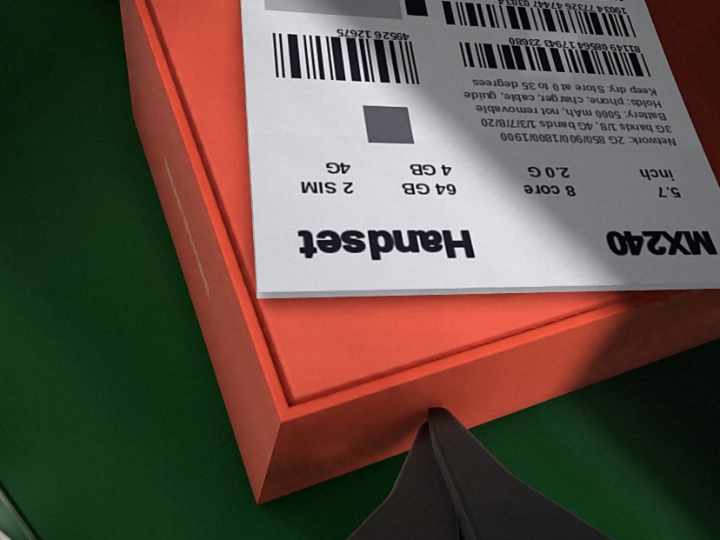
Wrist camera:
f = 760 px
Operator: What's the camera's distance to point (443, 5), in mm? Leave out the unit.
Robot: 132
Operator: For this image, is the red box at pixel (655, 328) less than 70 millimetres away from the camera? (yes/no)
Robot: No
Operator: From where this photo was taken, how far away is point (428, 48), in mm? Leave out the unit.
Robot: 127
